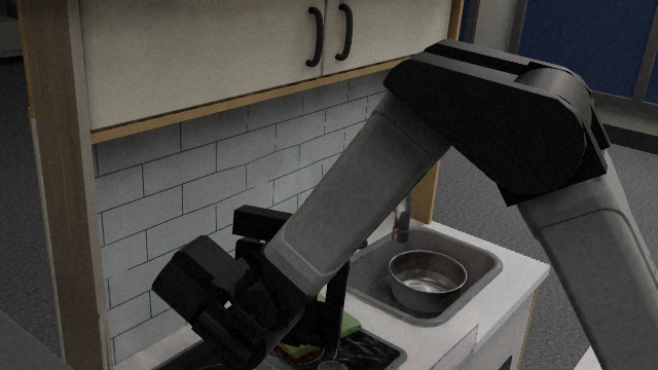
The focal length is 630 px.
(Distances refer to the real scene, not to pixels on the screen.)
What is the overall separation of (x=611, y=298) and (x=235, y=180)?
0.47m

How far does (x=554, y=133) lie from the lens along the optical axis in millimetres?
359

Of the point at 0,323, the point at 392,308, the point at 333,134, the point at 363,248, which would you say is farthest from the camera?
the point at 363,248

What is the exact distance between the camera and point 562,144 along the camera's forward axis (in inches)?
14.14

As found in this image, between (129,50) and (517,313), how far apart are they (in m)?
0.67

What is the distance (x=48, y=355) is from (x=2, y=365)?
0.02m

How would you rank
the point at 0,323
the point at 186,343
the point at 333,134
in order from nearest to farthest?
the point at 0,323
the point at 186,343
the point at 333,134

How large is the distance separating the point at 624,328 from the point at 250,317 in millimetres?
276

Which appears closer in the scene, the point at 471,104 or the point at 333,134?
the point at 471,104

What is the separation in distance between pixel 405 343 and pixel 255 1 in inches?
17.00

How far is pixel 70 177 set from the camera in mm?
517

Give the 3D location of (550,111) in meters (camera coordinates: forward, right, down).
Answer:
(0.356, 0.126, -0.042)

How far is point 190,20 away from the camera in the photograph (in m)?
0.55

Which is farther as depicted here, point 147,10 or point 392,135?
point 147,10

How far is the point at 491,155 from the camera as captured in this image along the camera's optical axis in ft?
1.24

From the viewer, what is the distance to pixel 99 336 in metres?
0.56

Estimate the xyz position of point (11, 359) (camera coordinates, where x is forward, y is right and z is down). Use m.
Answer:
(0.342, -0.173, 0.095)

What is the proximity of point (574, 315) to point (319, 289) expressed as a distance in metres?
1.71

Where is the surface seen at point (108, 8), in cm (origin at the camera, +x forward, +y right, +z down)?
(48.6, -17.1, -13.7)

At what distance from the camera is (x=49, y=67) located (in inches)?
19.29

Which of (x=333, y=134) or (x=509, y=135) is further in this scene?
(x=333, y=134)

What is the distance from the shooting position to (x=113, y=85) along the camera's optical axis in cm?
51.0

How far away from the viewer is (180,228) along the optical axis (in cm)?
70.7
